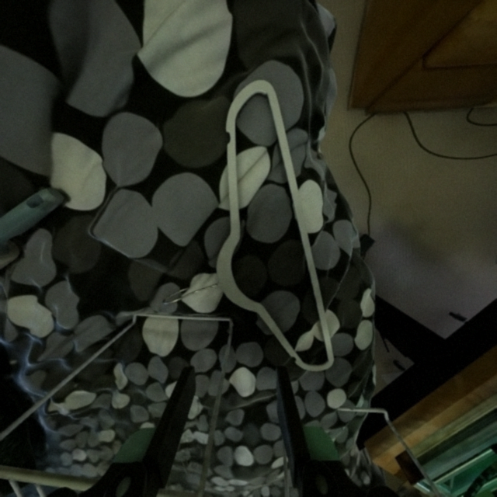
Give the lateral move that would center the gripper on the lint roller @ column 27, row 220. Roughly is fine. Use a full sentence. Measured sideways from the fingers, the position of the lint roller @ column 27, row 220 is 30 centimetres left.
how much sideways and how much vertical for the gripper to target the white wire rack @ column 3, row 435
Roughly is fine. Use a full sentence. The gripper is lined up with the white wire rack @ column 3, row 435 once it moves 25 centimetres left and 12 centimetres down.
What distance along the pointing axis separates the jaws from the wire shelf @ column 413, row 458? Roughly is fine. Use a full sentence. For the fingertips to be even with the wire shelf @ column 413, row 458, the arm must advance 8 centimetres.
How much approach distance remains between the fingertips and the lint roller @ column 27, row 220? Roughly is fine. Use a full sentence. Along the gripper's pointing direction, the lint roller @ column 27, row 220 lies ahead of the fingertips by 13 centimetres.
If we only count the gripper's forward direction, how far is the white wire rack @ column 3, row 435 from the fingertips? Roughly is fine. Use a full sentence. Only counting the approach direction, the white wire rack @ column 3, row 435 is forward of the fingertip plane by 3 centimetres.
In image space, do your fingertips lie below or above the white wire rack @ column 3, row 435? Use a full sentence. The fingertips appear above the white wire rack @ column 3, row 435 in the picture.
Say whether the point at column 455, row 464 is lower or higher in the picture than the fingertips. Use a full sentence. The point at column 455, row 464 is lower in the picture.
